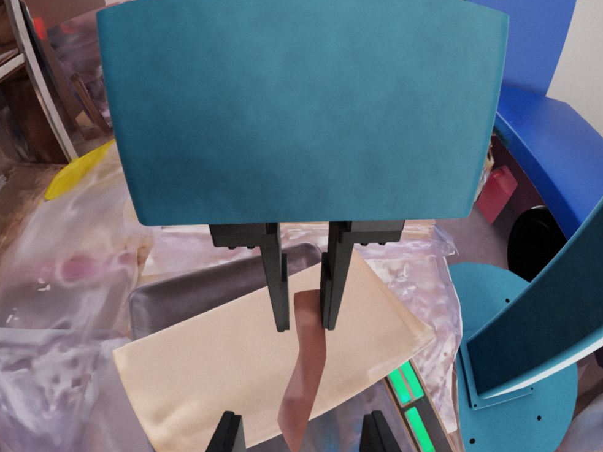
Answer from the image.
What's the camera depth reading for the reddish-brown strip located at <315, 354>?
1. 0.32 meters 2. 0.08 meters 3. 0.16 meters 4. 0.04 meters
3. 0.16 meters
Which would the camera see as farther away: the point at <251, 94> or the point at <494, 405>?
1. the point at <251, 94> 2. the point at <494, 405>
2. the point at <494, 405>
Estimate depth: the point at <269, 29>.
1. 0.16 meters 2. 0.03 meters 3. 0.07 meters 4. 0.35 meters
3. 0.07 meters
